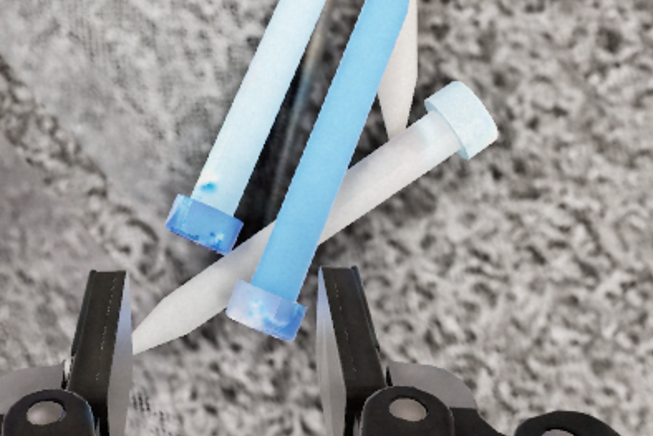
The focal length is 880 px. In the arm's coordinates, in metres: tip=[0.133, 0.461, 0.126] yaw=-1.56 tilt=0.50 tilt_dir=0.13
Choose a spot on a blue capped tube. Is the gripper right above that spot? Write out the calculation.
Blue capped tube: pixel (319, 181)
Going straight down, the gripper lands at: (240, 289)
Offset right in the image ≈ 0.022 m
Offset up in the image ≈ 0.031 m
Image right, in the arm's axes = (cos(yaw), sin(yaw)) = (cos(-1.56), sin(-1.56)) = (0.011, -1.000)
Image up, in the arm's axes = (-sin(yaw), cos(yaw)) = (1.000, 0.011)
Move = offset right * image right + offset up * image up = 0.022 * (0.011, -1.000) + 0.031 * (1.000, 0.011) = (0.031, -0.022) m
Goal = tip + move = (0.133, 0.461) + (0.031, -0.022) = (0.164, 0.439) m
Length of the move = sqrt(0.031^2 + (-0.022)^2) = 0.038 m
Lined up (within 0.02 m)? 0.038 >= 0.02, so no
